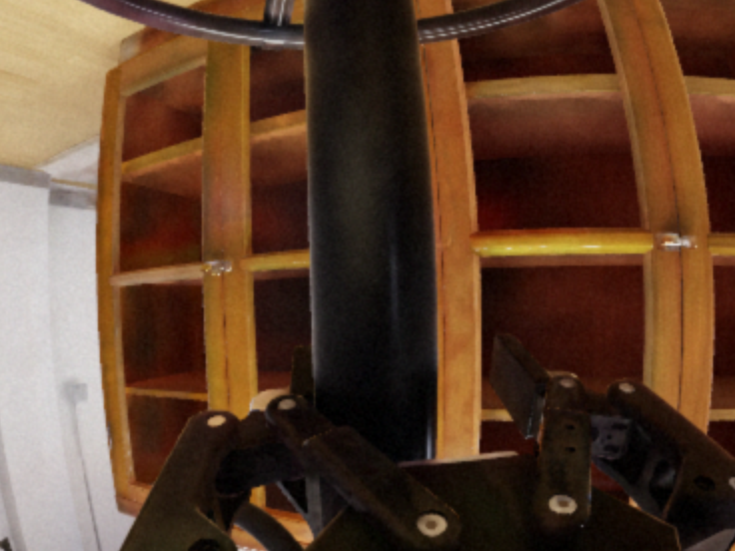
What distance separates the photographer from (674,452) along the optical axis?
9.6cm

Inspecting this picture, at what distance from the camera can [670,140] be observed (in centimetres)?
70.0

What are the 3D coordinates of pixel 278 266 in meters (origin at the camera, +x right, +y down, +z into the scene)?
(-0.179, -0.019, 0.938)

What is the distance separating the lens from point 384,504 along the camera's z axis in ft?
0.250

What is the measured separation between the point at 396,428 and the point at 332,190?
66 millimetres

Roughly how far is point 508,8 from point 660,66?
2.217 ft

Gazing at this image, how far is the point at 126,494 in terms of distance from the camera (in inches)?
41.71

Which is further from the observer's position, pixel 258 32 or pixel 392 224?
pixel 258 32

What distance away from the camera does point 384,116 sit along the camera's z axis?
0.410 ft

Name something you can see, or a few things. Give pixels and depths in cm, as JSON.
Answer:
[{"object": "dark coat rack", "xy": [376, 52], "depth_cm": 12.6}]

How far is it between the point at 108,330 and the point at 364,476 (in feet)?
4.005

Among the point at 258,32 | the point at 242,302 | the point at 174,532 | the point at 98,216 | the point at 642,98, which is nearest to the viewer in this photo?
the point at 174,532

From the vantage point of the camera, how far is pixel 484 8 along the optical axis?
0.271 m

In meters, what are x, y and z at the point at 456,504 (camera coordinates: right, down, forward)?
(0.018, 0.044, 0.084)

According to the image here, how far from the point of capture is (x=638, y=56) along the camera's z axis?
72.4 centimetres

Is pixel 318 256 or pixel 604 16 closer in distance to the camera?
pixel 318 256

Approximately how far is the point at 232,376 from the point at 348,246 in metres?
0.914

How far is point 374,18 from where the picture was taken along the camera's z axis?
4.99 inches
